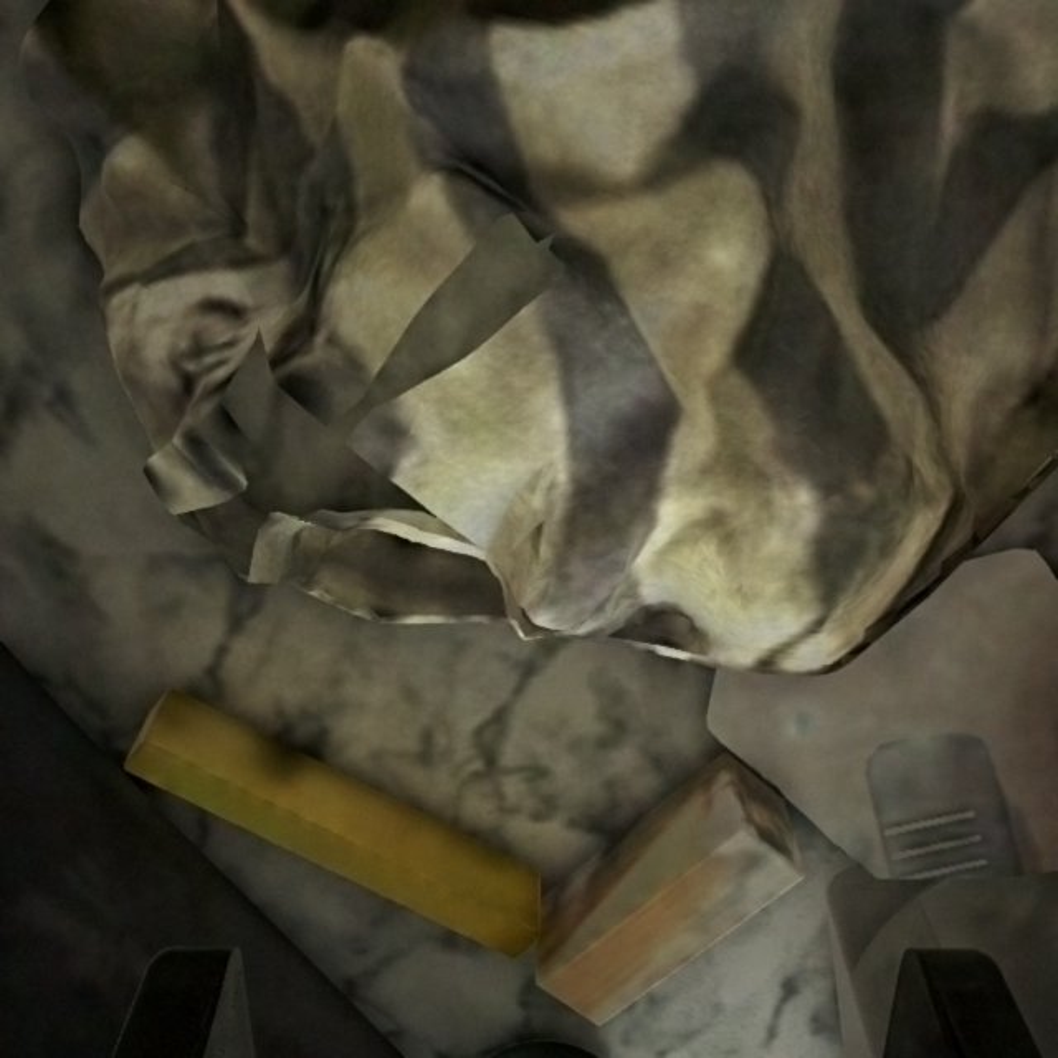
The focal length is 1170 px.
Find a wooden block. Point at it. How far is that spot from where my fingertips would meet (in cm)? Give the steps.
Where the fingertips would meet: at (567, 985), depth ≈ 10.4 cm
Wooden block: at (733, 838), depth ≈ 29.2 cm
Ahead = object depth - fingertip depth = 29.2 - 10.4 = 18.8 cm
Right of the fingertips ≈ 4.7 cm
Down from the fingertips ≈ 3.7 cm
Straight-line distance = √(ahead² + right² + down²) = √(18.8² + 4.7² + 3.7²) = 19.7 cm
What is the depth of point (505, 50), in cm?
17.5
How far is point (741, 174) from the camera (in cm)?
18.6
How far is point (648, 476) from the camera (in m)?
0.20
